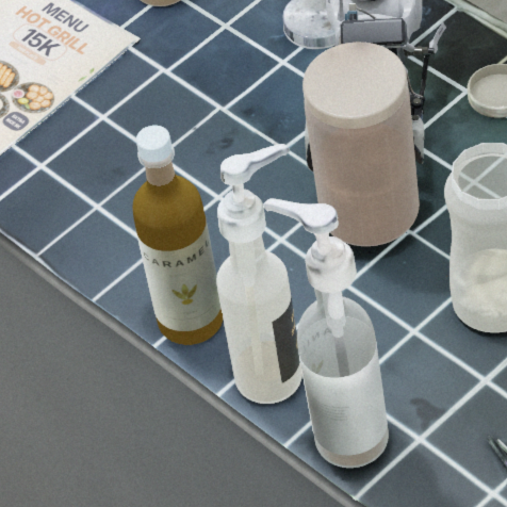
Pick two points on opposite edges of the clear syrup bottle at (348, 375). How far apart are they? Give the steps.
Actual size: about 7.5 cm
Opposite edges: (303, 382), (380, 371)
Size in the image = sqrt((380 - 303)^2 + (382 - 371)^2) = 78 px
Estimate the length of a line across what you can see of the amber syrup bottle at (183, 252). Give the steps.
Actual size: about 7.3 cm
Opposite edges: (142, 261), (211, 247)
Size in the image = sqrt((211 - 142)^2 + (261 - 247)^2) = 70 px
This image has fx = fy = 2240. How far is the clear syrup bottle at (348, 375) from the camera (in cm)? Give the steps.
Distance from the camera = focal length * actual size / size in the image = 2240 * 7.5 / 78 = 215.4 cm
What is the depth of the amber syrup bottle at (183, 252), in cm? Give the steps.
Distance from the camera = focal length * actual size / size in the image = 2240 * 7.3 / 70 = 233.6 cm
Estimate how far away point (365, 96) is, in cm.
228.1
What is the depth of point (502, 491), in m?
2.242
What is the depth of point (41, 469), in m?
3.092
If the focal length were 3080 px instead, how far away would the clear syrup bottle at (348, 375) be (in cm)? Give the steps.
Distance from the camera = focal length * actual size / size in the image = 3080 * 7.5 / 78 = 296.2 cm
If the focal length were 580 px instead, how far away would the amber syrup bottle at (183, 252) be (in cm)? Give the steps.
Distance from the camera = focal length * actual size / size in the image = 580 * 7.3 / 70 = 60.5 cm
